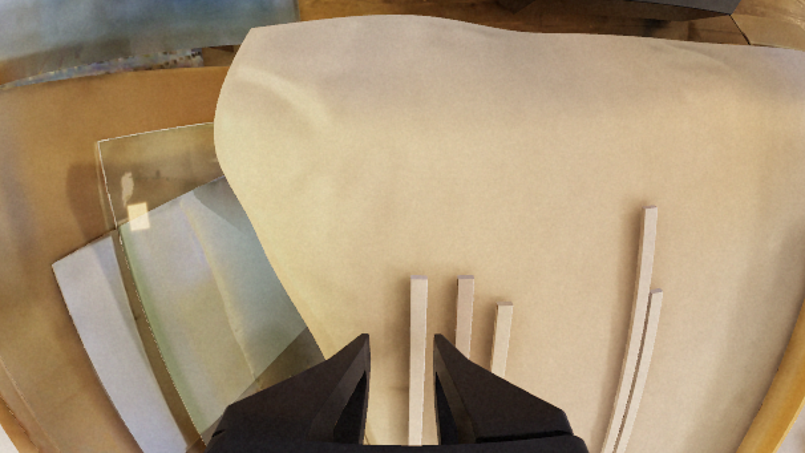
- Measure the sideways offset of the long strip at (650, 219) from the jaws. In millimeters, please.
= right 93
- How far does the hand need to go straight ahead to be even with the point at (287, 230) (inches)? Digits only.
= 0.5
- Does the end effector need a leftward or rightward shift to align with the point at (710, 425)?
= right
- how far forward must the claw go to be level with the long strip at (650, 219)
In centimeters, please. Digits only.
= 0.6
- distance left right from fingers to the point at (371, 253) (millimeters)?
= left 11
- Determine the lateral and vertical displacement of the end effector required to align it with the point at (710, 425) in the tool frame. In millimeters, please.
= right 194 / down 92
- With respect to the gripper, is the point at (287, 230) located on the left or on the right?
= left
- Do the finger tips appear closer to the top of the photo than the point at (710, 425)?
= yes
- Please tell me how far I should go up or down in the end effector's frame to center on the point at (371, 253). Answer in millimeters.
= up 34
